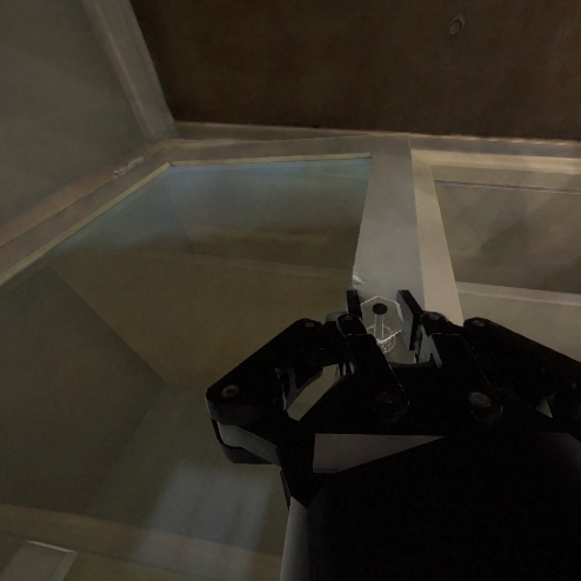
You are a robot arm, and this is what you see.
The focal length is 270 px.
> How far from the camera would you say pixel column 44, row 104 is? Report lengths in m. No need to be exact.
About 0.47 m
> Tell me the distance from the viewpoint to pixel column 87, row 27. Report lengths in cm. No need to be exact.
About 52 cm
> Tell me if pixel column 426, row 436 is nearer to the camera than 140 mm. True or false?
True
